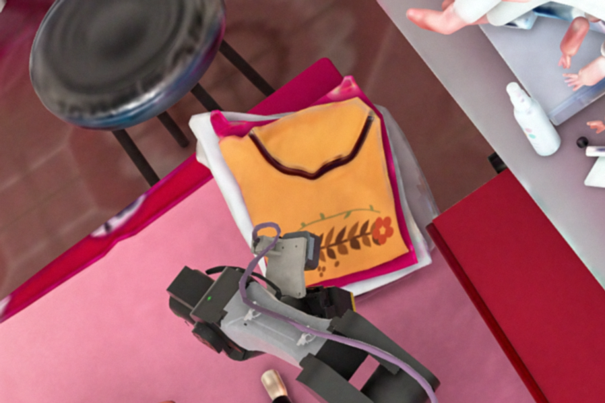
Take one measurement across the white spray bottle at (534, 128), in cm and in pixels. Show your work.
Physical span ≈ 3.0 cm
Edges: (526, 134), (548, 120)
Span in the image = sqrt((548 - 526)^2 + (134 - 120)^2) = 26 px
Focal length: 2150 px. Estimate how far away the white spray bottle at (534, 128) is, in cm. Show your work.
Depth = focal length * physical span / span in the image = 2150 * 3.0 / 26 = 248.1 cm
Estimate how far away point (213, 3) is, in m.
3.28
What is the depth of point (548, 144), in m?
2.42
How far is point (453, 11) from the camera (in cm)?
246.2
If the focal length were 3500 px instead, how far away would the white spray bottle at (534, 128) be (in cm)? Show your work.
Depth = focal length * physical span / span in the image = 3500 * 3.0 / 26 = 403.8 cm
